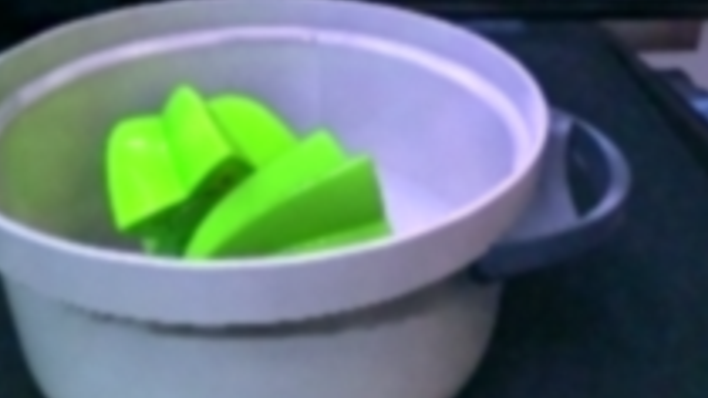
Camera distance of the white pot at 193,382? Give it in centimeters. Round it. Tell me briefly.
Answer: Its depth is about 12 cm.
Camera distance of the point at 18,264? Give it in centimeters. Round it. Tell me briefly.
Answer: Its depth is about 11 cm.
Camera distance of the point at 541,386? Give it in centimeters. Round it. Tell me briefly.
Answer: Its depth is about 16 cm.
Camera distance of the point at 187,166? Give it in centimeters. Round it. Tell me briefly.
Answer: Its depth is about 17 cm.
Camera distance of the point at 38,156? Give it in centimeters. Round it. Tell me briefly.
Answer: Its depth is about 17 cm.
Camera distance of the point at 268,48? Give it in centimeters. Round it. Tell me briefly.
Answer: Its depth is about 20 cm.
camera distance: the point at 483,11 less than the point at 507,72? Return a boolean.
Answer: false
